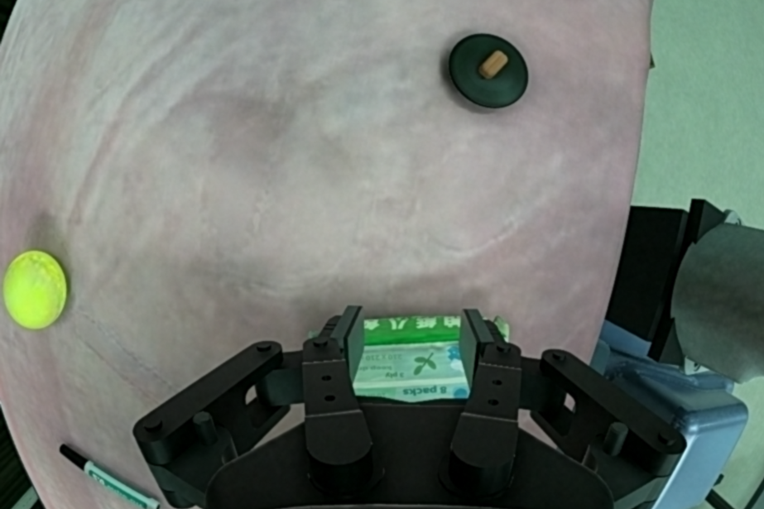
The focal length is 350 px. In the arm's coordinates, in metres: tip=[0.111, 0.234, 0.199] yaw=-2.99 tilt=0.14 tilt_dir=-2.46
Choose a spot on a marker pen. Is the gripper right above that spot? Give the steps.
Marker pen: at (145, 502)
Where the gripper would land: (395, 282)
Offset right in the picture ≈ -0.282 m
Offset up in the picture ≈ -0.245 m
Picture right, in the arm's axes = (cos(yaw), sin(yaw)) = (cos(-2.99), sin(-2.99)) = (-0.989, -0.151)
Picture up, in the arm's axes = (-sin(yaw), cos(yaw)) = (0.151, -0.989)
Move = offset right * picture right + offset up * picture up = -0.282 * (-0.989, -0.151) + (-0.245) * (0.151, -0.989) = (0.242, 0.285) m
Target = tip + move = (0.111, 0.234) + (0.242, 0.285) = (0.353, 0.519) m
Length of the move = sqrt(0.242^2 + 0.285^2) = 0.374 m
Lined up (within 0.02 m)? 0.374 >= 0.02, so no
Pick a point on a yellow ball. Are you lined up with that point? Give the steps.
Yellow ball: at (40, 279)
Where the gripper would land: (395, 282)
Offset right in the picture ≈ -0.294 m
Offset up in the picture ≈ 0.013 m
Picture right, in the arm's axes = (cos(yaw), sin(yaw)) = (cos(-2.99), sin(-2.99)) = (-0.989, -0.151)
Picture up, in the arm's axes = (-sin(yaw), cos(yaw)) = (0.151, -0.989)
Move = offset right * picture right + offset up * picture up = -0.294 * (-0.989, -0.151) + 0.013 * (0.151, -0.989) = (0.293, 0.032) m
Target = tip + move = (0.111, 0.234) + (0.293, 0.032) = (0.404, 0.266) m
Length of the move = sqrt(0.293^2 + 0.032^2) = 0.295 m
Lined up (within 0.02 m)? 0.295 >= 0.02, so no
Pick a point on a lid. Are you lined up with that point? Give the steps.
Lid: at (487, 81)
Where the gripper would land: (395, 282)
Offset right in the picture ≈ 0.058 m
Offset up in the picture ≈ 0.147 m
Picture right, in the arm's axes = (cos(yaw), sin(yaw)) = (cos(-2.99), sin(-2.99)) = (-0.989, -0.151)
Picture up, in the arm's axes = (-sin(yaw), cos(yaw)) = (0.151, -0.989)
Move = offset right * picture right + offset up * picture up = 0.058 * (-0.989, -0.151) + 0.147 * (0.151, -0.989) = (-0.035, -0.154) m
Target = tip + move = (0.111, 0.234) + (-0.035, -0.154) = (0.076, 0.080) m
Length of the move = sqrt((-0.035)^2 + (-0.154)^2) = 0.158 m
Lined up (within 0.02 m)? 0.158 >= 0.02, so no
